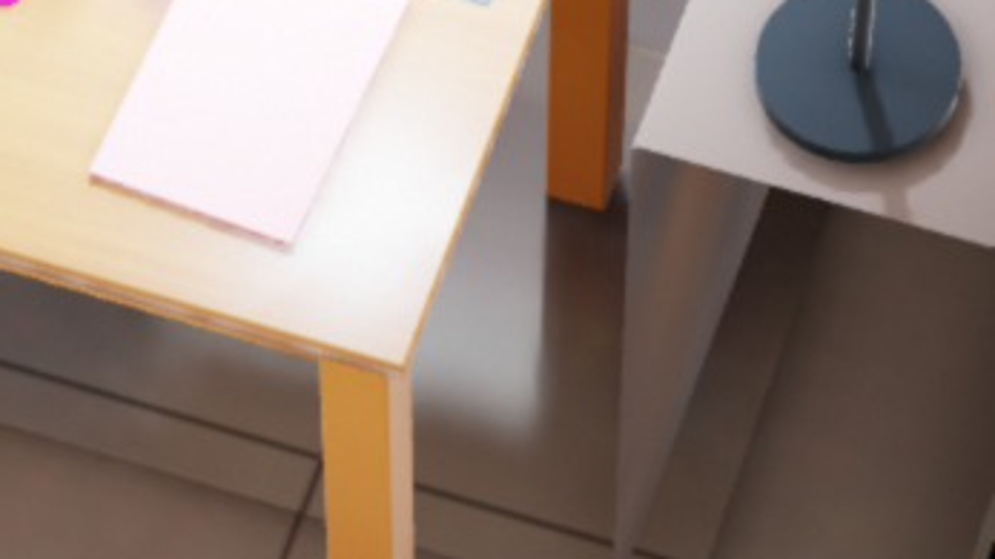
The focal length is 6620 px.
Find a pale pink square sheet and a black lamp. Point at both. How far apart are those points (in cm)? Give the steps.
Pale pink square sheet: pixel (239, 75), depth ≈ 449.9 cm
Black lamp: pixel (867, 78), depth ≈ 448.2 cm
Offset across the image ≈ 42.5 cm
Depth offset = 449.9 - 448.2 = 1.7 cm
Distance = sqrt(offset across the image^2 + depth offset^2) = sqrt(42.5^2 + 1.7^2) = 42.5 cm
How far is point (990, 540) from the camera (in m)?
5.055
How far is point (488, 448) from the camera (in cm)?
519.2
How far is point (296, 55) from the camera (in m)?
4.504
